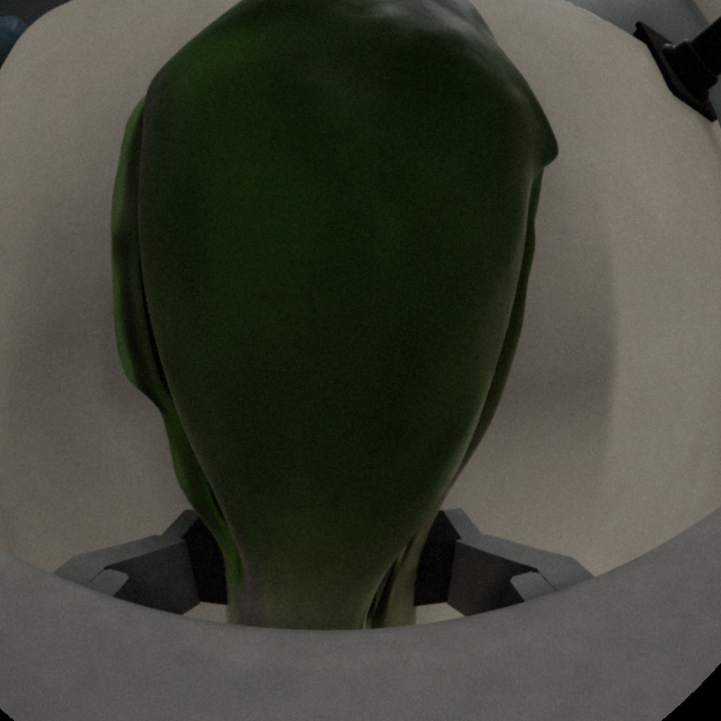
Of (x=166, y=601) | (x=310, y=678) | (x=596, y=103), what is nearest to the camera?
(x=310, y=678)

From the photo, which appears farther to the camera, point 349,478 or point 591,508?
point 591,508

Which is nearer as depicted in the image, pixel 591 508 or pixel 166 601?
pixel 166 601

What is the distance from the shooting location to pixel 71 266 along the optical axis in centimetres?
10.5

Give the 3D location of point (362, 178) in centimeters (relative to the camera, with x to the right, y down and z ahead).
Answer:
(0.0, -1.6, 2.8)

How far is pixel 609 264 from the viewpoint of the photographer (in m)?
0.13

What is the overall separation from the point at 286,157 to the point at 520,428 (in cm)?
12.7

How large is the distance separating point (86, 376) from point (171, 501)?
0.196 feet

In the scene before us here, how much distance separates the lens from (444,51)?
30mm

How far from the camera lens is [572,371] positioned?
4.98 inches

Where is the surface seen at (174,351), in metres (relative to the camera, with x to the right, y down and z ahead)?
(-0.025, -0.001, 0.043)

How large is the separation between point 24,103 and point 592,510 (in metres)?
0.38

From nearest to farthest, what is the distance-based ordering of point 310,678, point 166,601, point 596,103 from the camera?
point 310,678
point 166,601
point 596,103

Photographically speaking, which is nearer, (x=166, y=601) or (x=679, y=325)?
(x=166, y=601)

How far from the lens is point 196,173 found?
1.33 inches

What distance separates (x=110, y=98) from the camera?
0.10m

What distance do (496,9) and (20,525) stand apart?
389 mm

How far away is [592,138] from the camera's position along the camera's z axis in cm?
12.4

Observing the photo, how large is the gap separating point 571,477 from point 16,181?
302 millimetres

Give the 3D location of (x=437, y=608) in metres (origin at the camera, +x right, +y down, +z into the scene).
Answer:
(0.035, 0.110, 0.127)

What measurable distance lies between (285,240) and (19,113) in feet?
0.78

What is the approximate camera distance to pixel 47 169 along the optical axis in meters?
0.10

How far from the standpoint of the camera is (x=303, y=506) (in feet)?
0.14
